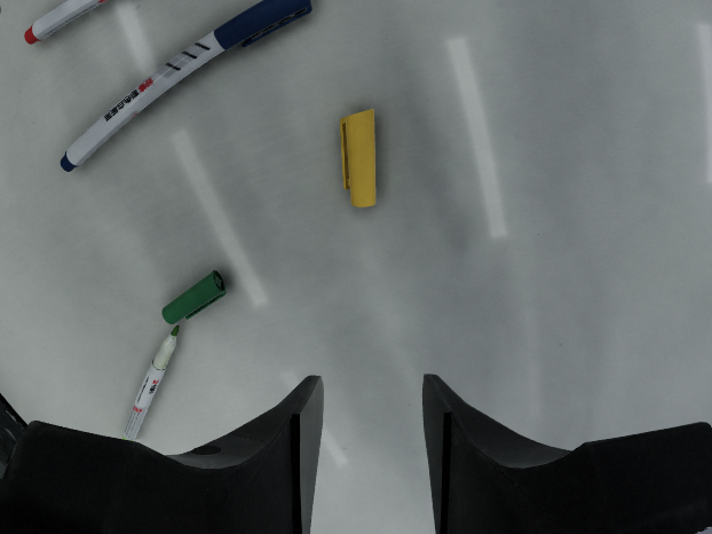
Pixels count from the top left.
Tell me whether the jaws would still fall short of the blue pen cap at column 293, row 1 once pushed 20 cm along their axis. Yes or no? no
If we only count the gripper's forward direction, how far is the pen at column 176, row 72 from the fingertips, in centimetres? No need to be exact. 8 cm
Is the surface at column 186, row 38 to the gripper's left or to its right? left
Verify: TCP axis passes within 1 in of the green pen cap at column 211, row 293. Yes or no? no
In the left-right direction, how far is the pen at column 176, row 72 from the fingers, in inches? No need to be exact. left 3 in
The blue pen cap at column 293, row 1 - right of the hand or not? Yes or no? no
